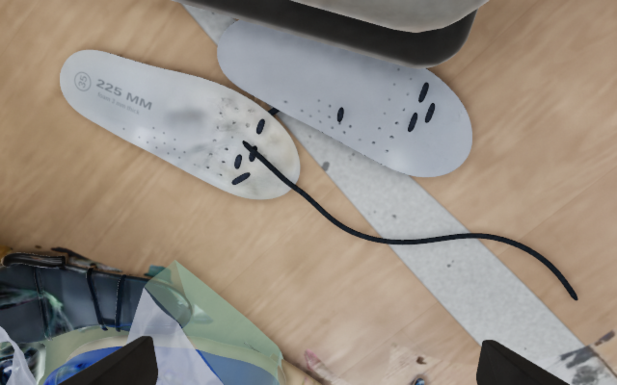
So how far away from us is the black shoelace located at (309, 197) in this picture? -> 350 millimeters
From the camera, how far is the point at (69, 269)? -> 385 millimeters
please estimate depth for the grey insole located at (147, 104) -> 336 millimeters
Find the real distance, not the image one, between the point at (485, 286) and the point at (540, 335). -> 71 millimeters
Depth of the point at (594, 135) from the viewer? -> 317 millimeters
